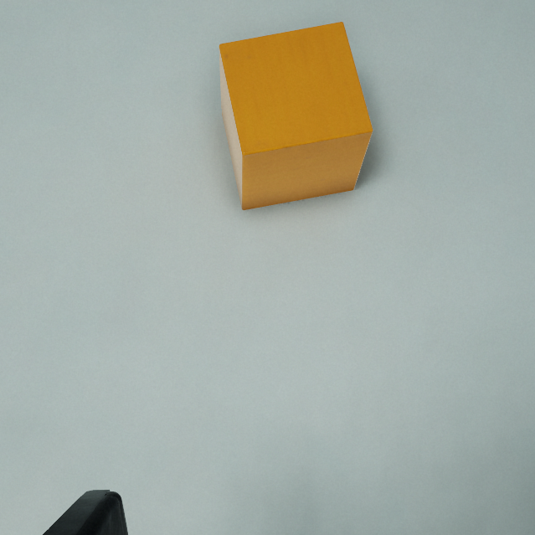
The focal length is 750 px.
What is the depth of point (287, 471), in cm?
23.3
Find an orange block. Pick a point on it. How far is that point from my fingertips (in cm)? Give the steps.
Where the fingertips would meet: at (333, 527), depth ≈ 12.2 cm
Orange block: at (291, 129), depth ≈ 22.2 cm
Ahead = object depth - fingertip depth = 22.2 - 12.2 = 10.0 cm
Right of the fingertips ≈ 0.6 cm
Down from the fingertips ≈ -9.0 cm
Total distance = √(ahead² + right² + down²) = √(10.0² + 0.6² + (-9.0)²) = 13.5 cm
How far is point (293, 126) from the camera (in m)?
0.222
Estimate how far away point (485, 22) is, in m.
0.274
